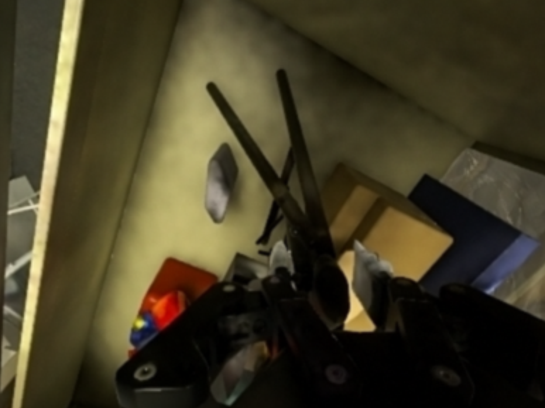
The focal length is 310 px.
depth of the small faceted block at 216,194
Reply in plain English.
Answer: It's about 271 mm away.
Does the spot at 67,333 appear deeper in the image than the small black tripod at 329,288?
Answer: Yes
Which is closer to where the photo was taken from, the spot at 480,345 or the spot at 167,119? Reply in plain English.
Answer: It looks like the spot at 480,345 is nearer.
